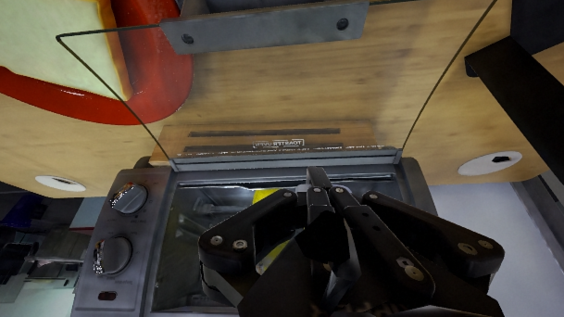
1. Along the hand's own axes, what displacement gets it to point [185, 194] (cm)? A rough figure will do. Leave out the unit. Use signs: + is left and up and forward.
(16, -8, 10)
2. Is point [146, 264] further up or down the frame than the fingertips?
down
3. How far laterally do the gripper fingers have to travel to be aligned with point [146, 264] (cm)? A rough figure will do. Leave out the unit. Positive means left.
17
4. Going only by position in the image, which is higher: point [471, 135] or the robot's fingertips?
point [471, 135]
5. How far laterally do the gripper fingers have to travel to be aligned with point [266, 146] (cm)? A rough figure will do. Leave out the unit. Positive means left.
4
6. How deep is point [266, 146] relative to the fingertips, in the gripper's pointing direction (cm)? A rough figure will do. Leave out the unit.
8
